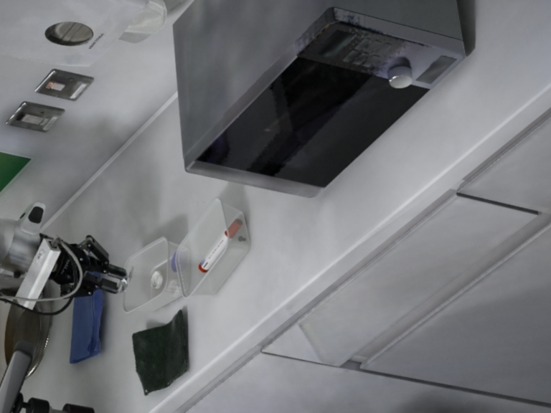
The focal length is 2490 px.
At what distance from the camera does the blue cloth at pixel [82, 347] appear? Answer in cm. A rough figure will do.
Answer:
474 cm.
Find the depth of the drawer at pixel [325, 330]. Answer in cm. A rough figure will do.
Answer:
423 cm.
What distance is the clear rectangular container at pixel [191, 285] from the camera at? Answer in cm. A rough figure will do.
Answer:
435 cm.
